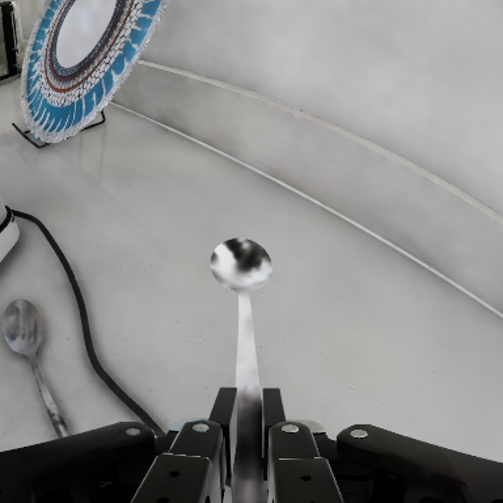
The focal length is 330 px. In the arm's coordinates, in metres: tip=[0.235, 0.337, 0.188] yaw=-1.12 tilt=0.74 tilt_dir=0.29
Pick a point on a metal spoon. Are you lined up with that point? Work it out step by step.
Metal spoon: at (15, 318)
Where the gripper would land if lowered vertically: (230, 454)
Gap right in the image ≈ -0.198 m
Gap up in the image ≈ 0.080 m
Image right, in the arm's axes = (cos(yaw), sin(yaw)) = (cos(-1.12), sin(-1.12)) = (0.436, -0.900)
Image up, in the arm's axes = (-sin(yaw), cos(yaw)) = (0.900, 0.436)
Move = gap right × image right + gap up × image up = -0.198 × (0.436, -0.900) + 0.080 × (0.900, 0.436) = (-0.014, 0.213) m
Target = tip + move = (0.235, 0.337) + (-0.014, 0.213) = (0.221, 0.550) m
Distance to move = √((-0.014)² + 0.213²) = 0.213 m
Lined up (within 0.02 m)? 0.213 ≥ 0.02, so no
